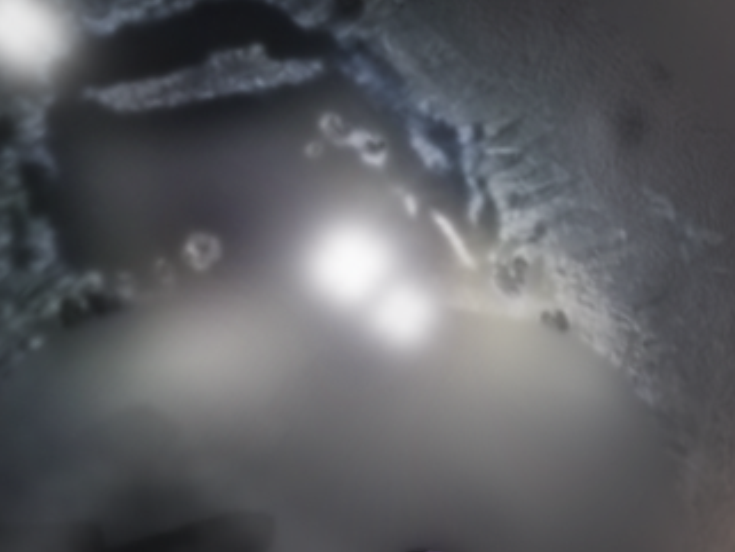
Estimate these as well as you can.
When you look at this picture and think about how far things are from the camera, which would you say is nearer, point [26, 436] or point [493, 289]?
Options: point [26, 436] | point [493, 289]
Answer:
point [26, 436]
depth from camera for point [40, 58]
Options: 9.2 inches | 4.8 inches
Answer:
4.8 inches
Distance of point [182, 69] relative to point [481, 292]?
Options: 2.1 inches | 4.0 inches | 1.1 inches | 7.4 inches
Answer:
4.0 inches
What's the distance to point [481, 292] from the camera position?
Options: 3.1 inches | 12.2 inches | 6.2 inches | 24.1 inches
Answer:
6.2 inches
